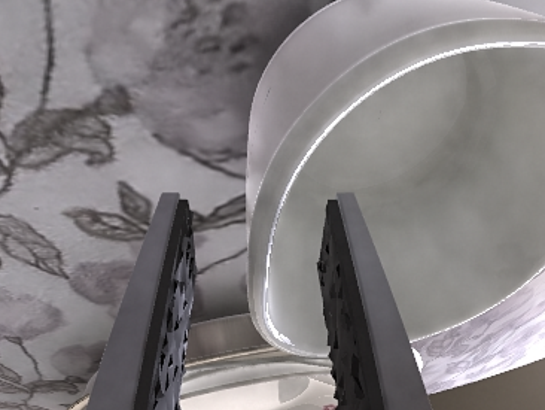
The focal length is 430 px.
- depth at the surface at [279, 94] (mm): 86
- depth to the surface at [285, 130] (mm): 73
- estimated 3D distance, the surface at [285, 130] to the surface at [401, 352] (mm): 41
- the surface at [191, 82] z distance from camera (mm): 123
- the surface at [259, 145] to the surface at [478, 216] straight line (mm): 103
